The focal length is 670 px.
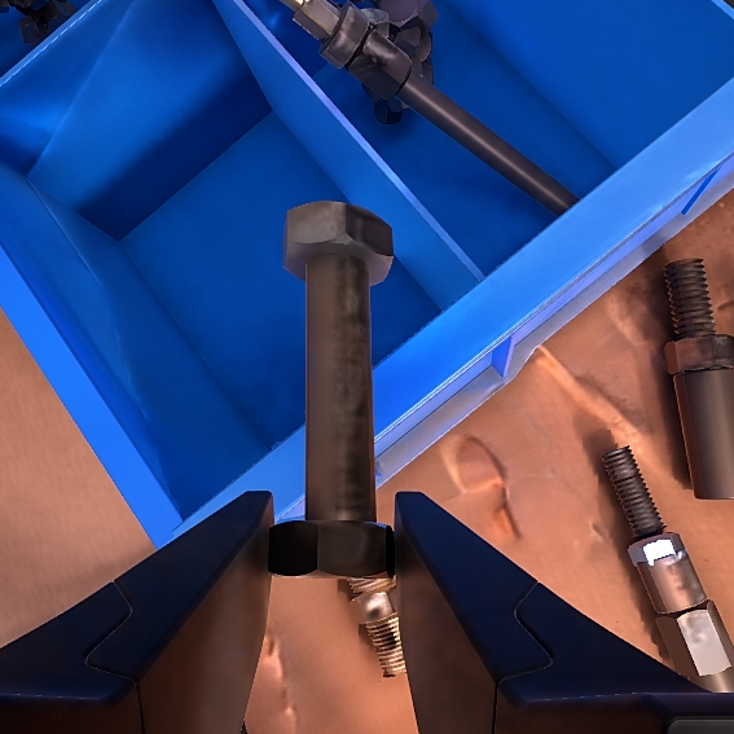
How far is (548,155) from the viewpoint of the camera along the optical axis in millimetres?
312

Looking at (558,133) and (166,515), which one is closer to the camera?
(166,515)

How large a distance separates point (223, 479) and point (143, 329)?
0.079 m

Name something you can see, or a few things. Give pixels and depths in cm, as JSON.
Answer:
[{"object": "dark metal rod", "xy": [408, 86], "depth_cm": 25.5}, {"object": "thick dark threaded cylinder", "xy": [720, 469], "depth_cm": 26.1}, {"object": "double-headed bolt", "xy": [347, 545], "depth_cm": 9.3}, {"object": "threaded metal rod", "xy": [676, 580], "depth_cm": 25.9}]

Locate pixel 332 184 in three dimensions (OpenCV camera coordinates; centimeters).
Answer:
(-1.7, -8.9, 32.7)

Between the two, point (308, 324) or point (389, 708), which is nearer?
point (308, 324)

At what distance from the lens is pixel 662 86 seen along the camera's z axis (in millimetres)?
240

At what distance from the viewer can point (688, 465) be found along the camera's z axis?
0.284 meters

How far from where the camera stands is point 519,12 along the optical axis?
0.285 meters

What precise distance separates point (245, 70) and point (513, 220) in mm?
141

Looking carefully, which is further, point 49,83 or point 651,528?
point 651,528

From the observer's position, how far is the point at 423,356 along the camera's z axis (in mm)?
166

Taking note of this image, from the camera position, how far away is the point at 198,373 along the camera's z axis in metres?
0.294

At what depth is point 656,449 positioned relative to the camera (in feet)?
0.943

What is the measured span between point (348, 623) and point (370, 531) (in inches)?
8.63

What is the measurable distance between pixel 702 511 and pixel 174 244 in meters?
0.272

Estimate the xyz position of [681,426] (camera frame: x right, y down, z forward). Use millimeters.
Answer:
(134, 25, 288)

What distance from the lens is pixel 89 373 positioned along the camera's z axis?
183 mm
